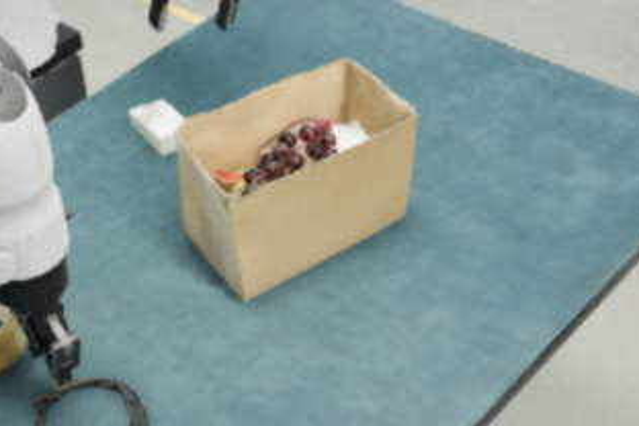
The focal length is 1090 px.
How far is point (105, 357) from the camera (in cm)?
116.8
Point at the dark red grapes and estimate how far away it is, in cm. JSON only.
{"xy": [289, 158], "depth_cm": 117.5}
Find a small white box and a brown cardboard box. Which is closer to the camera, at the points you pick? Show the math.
Small white box: at (164, 119), depth ≈ 140.3 cm
Brown cardboard box: at (238, 248), depth ≈ 115.1 cm
Depths: 115.1 < 140.3
Closer to the camera: brown cardboard box
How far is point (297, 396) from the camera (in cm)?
111.0
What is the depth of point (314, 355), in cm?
114.6
